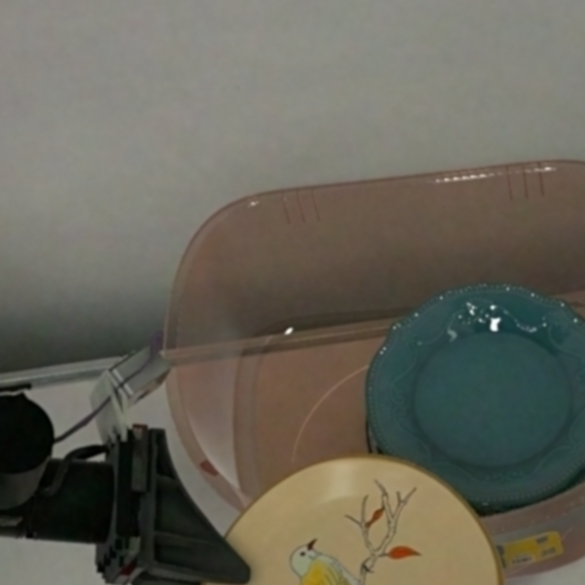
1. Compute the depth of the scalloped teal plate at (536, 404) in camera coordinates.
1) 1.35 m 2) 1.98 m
1)
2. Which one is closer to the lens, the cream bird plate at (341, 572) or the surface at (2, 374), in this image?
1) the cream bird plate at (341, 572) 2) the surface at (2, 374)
1)
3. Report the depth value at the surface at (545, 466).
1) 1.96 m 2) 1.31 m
2)
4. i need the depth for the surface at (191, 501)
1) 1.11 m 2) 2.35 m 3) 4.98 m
1)
